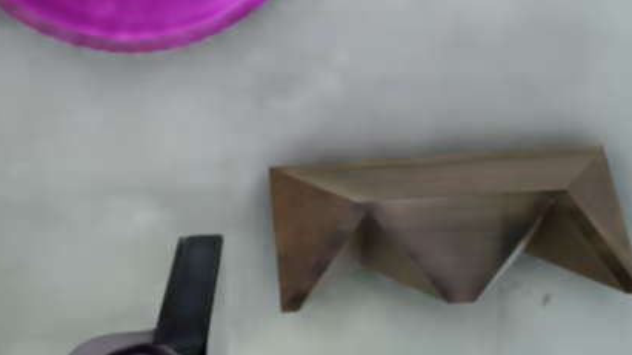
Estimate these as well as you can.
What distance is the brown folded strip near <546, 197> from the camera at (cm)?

Around 17.0 centimetres

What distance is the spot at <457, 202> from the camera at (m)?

Around 0.169 metres

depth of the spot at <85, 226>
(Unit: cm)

Around 19.0 centimetres

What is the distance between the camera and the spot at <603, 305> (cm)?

Around 20.3 centimetres

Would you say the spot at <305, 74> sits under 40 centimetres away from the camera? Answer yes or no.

Yes

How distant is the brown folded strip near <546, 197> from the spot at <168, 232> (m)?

Around 0.072 metres

